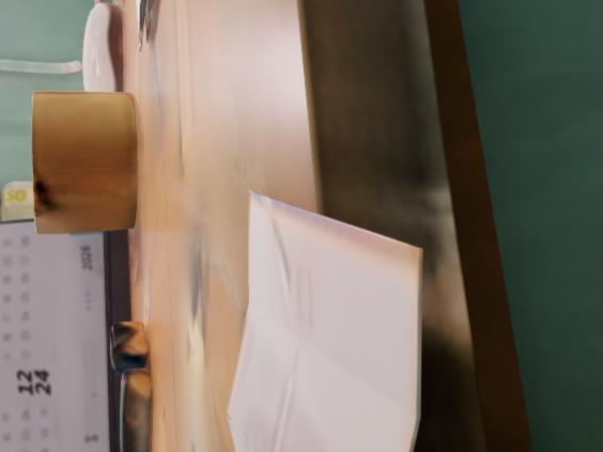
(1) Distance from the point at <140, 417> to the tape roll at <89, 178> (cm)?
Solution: About 15.4 centimetres.
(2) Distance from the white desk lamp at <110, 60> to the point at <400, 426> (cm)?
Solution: About 57.5 centimetres.
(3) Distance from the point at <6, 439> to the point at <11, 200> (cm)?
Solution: About 18.9 centimetres.
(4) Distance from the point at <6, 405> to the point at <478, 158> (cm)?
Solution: About 46.6 centimetres.
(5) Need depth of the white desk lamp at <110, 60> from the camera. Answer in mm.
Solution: 635 millimetres, roughly.
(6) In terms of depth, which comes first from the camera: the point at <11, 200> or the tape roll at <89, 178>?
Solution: Looks like the tape roll at <89, 178>.
